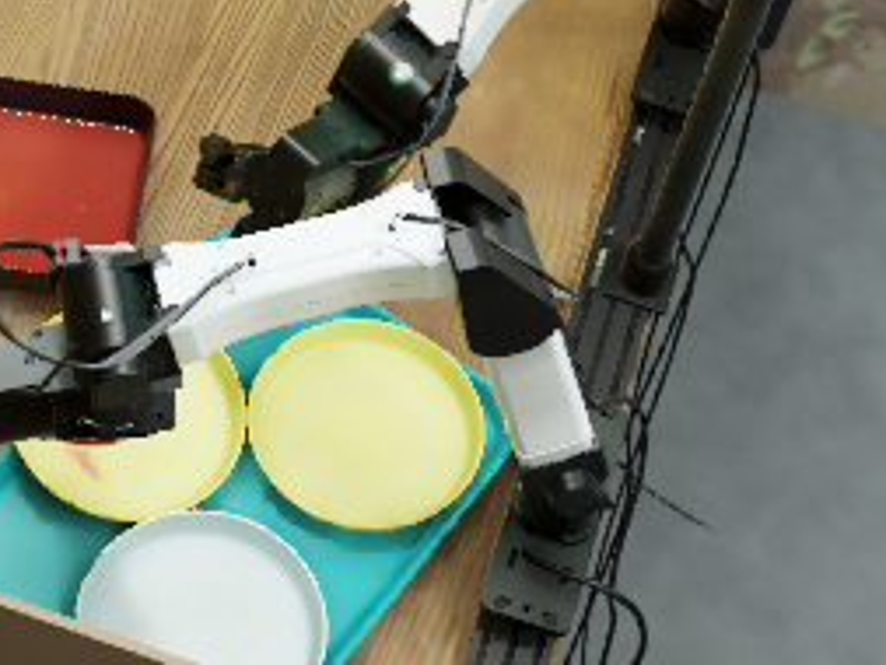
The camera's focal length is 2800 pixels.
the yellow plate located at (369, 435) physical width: 18 centimeters.
